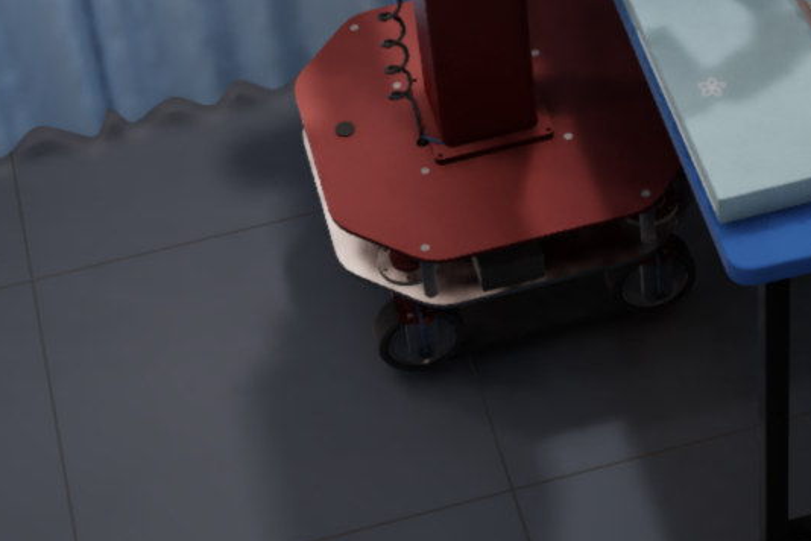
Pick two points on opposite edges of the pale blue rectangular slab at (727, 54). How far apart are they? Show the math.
True size ≈ 20.1 cm
Endpoints: (659, 84), (807, 19)
Size in the image = √((807 - 659)² + (84 - 19)²) = 162 px
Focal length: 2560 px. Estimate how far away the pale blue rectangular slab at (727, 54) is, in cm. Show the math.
Distance = focal length · true size / size in the image = 2560 · 20.1 / 162 = 317.6 cm
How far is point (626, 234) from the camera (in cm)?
358.6
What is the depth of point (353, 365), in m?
3.742
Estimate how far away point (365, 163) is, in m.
3.587
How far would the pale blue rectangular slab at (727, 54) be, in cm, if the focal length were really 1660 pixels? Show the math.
Distance = focal length · true size / size in the image = 1660 · 20.1 / 162 = 206.0 cm
